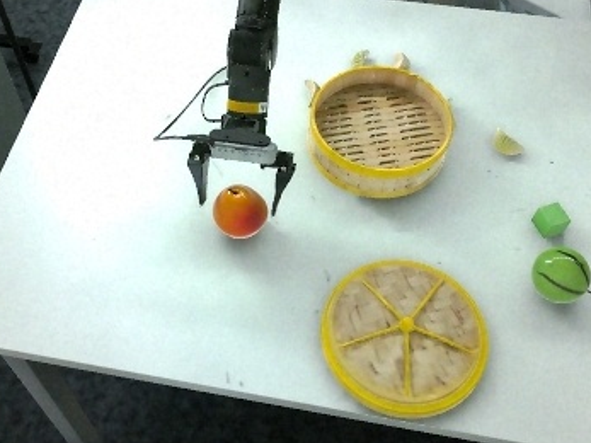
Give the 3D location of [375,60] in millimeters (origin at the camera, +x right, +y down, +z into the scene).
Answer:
(140, -284, 1286)

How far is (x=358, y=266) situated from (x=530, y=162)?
34.0cm

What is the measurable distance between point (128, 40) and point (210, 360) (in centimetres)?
63.3

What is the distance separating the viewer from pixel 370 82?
1218 mm

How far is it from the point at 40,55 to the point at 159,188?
141.0 cm

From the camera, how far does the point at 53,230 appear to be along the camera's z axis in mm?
1075

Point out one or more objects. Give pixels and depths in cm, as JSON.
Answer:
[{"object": "bamboo steamer lid", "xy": [389, 353], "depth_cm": 96.2}, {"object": "green cube", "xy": [552, 217], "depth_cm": 108.0}, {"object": "green toy watermelon", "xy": [569, 278], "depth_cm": 98.6}, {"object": "orange pear", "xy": [232, 217], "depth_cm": 102.4}]

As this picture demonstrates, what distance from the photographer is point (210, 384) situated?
0.96 m

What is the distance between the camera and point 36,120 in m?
1.19

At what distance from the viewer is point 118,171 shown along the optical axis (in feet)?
3.73

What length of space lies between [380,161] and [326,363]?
13.04 inches

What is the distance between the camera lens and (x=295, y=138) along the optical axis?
1185 mm

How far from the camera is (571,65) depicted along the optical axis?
4.243 feet

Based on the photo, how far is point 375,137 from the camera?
1.16 m

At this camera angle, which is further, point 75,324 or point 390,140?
point 390,140

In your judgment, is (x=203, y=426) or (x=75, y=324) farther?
(x=203, y=426)

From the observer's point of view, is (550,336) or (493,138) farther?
(493,138)

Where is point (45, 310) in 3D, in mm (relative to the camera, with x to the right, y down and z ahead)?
(-349, 124, 1006)
